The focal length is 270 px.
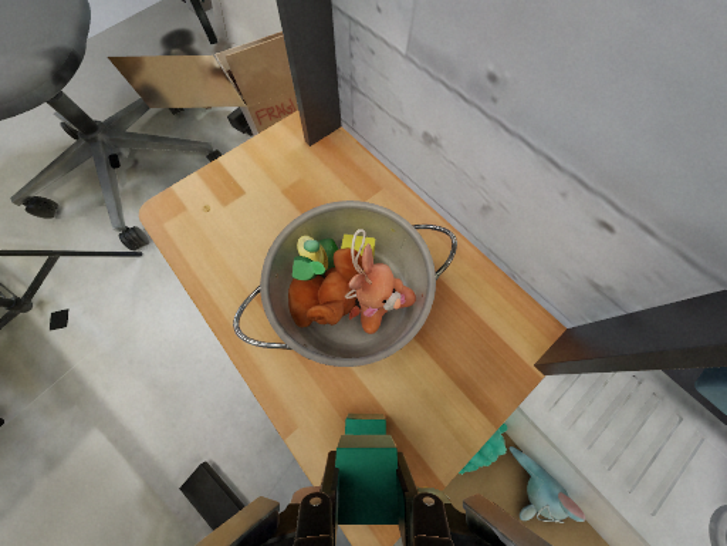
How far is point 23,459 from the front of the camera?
2.319ft

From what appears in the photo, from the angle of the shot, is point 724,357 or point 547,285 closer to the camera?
point 724,357

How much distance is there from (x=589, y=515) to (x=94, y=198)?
151.1 centimetres

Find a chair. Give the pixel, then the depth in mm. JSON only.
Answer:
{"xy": [56, 43], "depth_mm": 570}

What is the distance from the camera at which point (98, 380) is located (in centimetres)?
77.4

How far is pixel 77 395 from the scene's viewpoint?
76.0cm

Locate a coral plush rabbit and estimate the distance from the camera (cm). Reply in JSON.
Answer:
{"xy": [374, 286], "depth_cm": 19.7}

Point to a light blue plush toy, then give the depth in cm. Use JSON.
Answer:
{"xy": [545, 496], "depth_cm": 26.4}

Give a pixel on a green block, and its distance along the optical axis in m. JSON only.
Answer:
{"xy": [365, 492], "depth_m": 0.122}

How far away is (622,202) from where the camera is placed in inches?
5.87

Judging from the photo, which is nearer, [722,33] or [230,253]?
[722,33]

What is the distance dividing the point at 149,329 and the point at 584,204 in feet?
3.45

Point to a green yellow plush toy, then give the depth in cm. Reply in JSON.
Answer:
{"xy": [311, 260], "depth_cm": 21.6}

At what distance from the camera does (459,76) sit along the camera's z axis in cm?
17.6

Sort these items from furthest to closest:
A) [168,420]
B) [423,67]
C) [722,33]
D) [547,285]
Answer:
[168,420], [547,285], [423,67], [722,33]

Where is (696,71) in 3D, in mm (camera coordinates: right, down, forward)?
(127, -77, 103)

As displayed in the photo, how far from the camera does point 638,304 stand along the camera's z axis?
17.9cm

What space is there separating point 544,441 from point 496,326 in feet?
0.33

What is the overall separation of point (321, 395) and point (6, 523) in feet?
3.52

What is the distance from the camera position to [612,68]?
11.9 centimetres

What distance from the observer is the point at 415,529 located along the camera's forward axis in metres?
0.09

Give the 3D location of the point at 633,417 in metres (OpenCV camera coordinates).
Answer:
(0.221, 0.118, 0.220)
